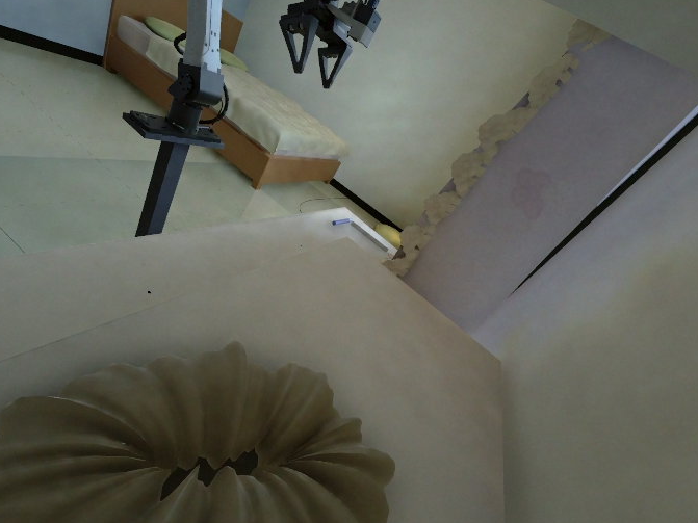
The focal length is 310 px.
Point <577, 388> appears at a camera distance of 115 mm.
From the lens, point <557, 210> is about 202 mm away.
From the viewpoint of this photo, point <407, 425> is 107 mm away.
The straight-line distance between point <557, 210> and point <667, 367> is 135 mm.
The camera is separated from point <667, 367> by 91 mm.
Relative to the camera, point <21, 187> sits at a depth of 1246 mm.
The camera is separated from point <335, 71> by 574 mm.
From where the picture was taken, point <53, 336> is about 254 mm away.
